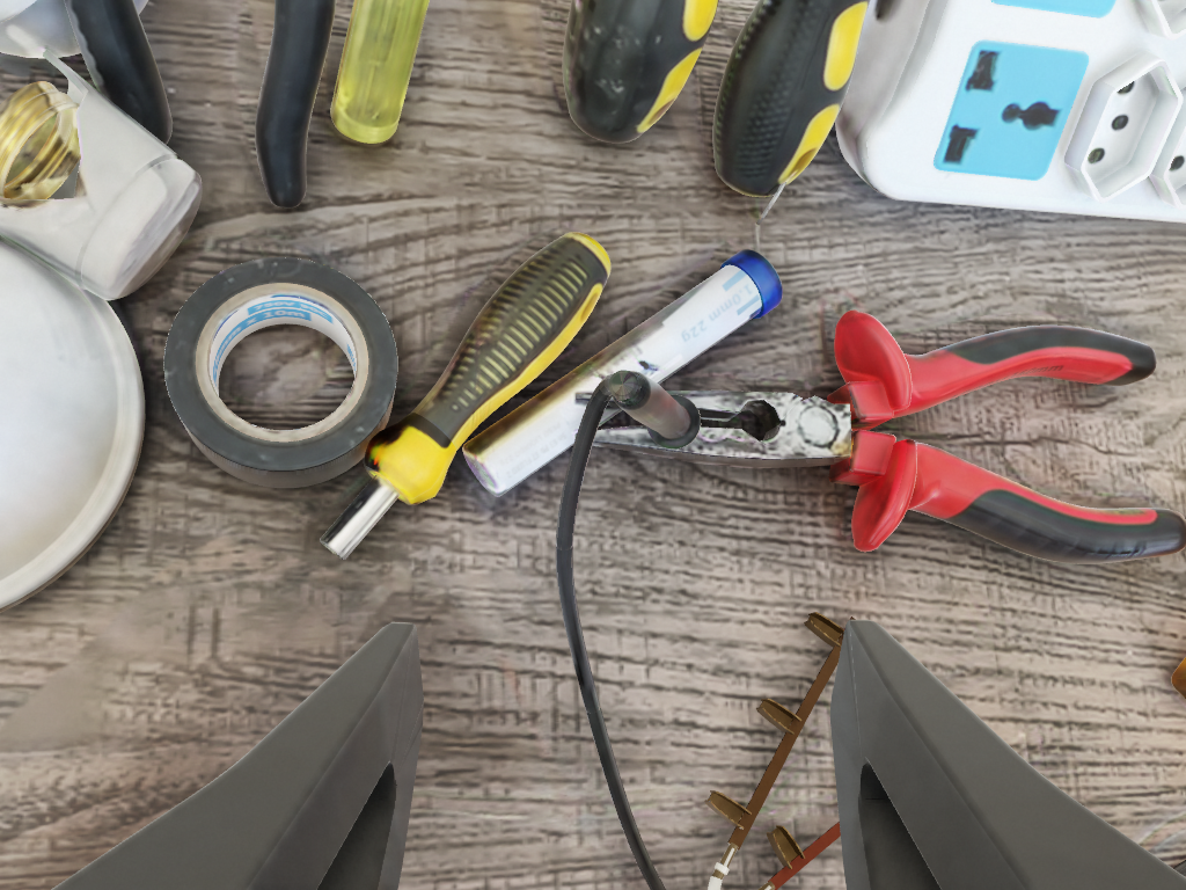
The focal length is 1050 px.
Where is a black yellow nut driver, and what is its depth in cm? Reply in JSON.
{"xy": [570, 286], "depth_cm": 25.0}
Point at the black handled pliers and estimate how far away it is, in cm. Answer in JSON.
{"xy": [288, 65], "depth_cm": 22.5}
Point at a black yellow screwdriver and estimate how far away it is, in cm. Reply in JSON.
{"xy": [767, 118], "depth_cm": 25.7}
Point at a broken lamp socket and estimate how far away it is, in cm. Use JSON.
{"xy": [123, 185], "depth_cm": 21.7}
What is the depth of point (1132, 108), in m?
0.28
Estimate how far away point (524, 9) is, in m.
0.29
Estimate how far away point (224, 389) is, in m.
0.25
